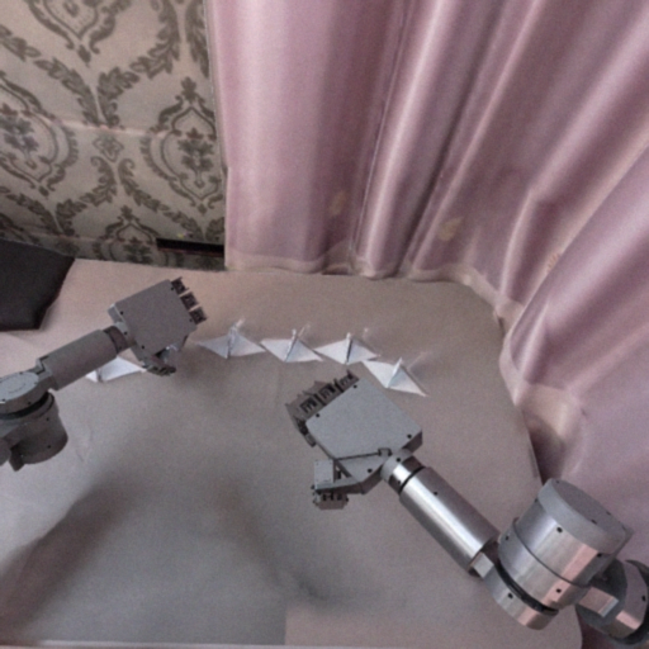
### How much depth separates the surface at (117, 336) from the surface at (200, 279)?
34.5 centimetres

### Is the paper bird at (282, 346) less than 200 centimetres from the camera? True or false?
true

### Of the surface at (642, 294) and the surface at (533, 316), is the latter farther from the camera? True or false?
true

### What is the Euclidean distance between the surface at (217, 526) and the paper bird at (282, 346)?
35.5 centimetres

